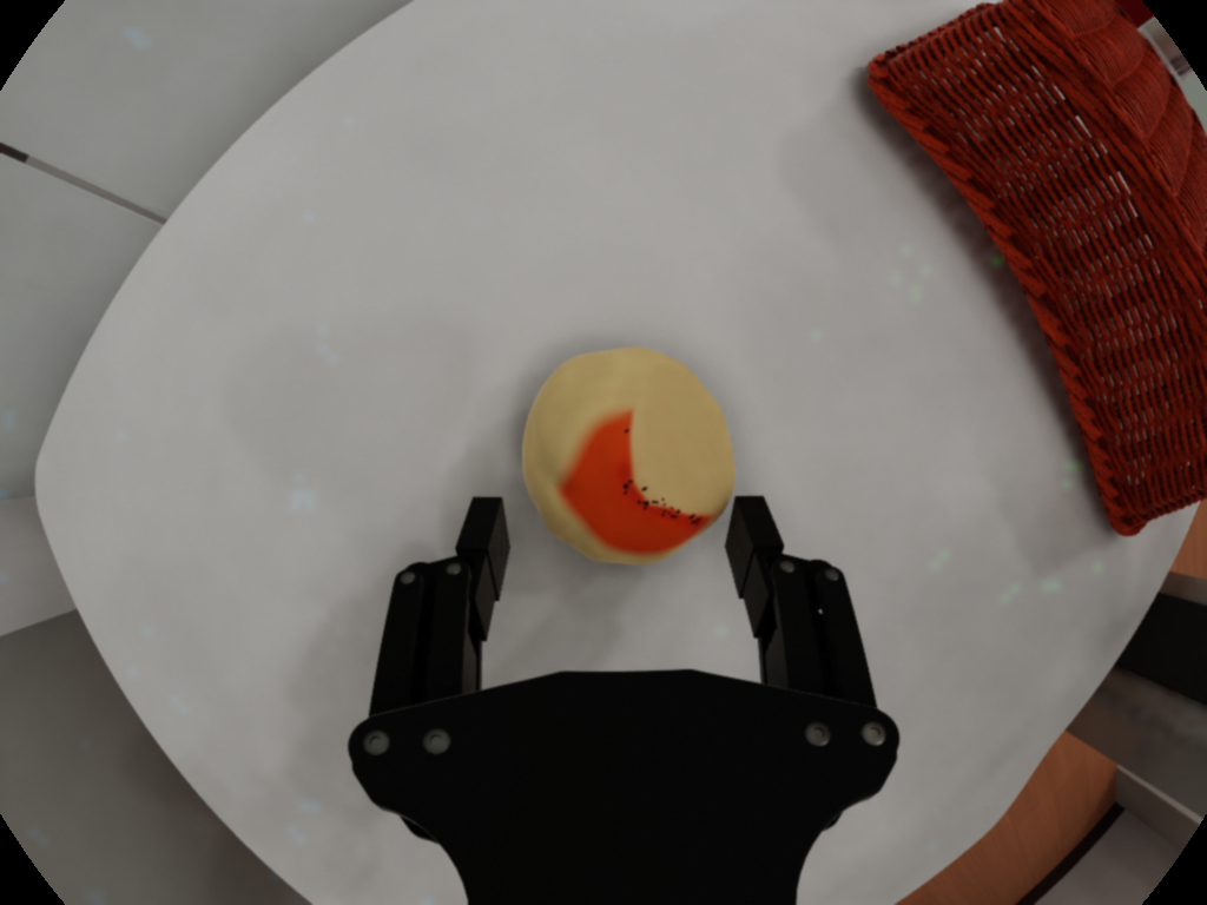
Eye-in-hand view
**Question:** Would you mind estimating how wide the round pastry at <604, 423> is? I need it in millimeters.
**Answer:** 56 mm.

**Question:** In this picture, how far from the camera is the round pastry at <604, 423>? I need it in millimeters.
**Answer:** 109 mm.

**Question:** Could you work out the distance between the round pastry at <604, 423> and the reddish-brown basket at <1040, 272>? I need it in millimeters.
**Answer:** 188 mm.

